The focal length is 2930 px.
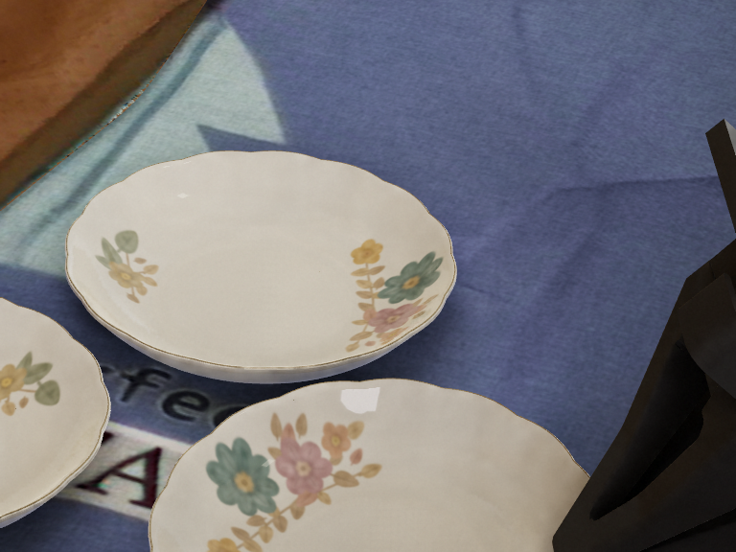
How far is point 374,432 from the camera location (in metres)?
0.763

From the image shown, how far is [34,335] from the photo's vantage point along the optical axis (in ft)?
2.686

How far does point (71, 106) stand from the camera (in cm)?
94.5

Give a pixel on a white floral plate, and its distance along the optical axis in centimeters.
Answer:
(239, 292), 86.3 centimeters

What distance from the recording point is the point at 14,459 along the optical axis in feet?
2.594

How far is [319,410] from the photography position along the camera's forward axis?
0.762 meters

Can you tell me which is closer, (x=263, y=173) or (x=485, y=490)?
(x=485, y=490)

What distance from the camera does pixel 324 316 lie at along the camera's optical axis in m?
0.855

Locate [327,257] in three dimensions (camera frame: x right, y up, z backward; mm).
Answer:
(-12, 6, -880)

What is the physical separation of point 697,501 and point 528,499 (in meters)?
0.072

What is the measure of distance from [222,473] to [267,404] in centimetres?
2.3

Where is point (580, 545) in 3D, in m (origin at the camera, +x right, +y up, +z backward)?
(0.052, -0.066, -0.714)

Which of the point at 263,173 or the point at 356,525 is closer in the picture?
the point at 356,525

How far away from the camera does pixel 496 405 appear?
0.757 meters

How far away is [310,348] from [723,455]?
0.653 feet

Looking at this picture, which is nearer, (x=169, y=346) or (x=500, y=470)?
(x=500, y=470)

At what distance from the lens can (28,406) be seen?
0.807m

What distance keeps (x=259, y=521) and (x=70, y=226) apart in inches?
5.86
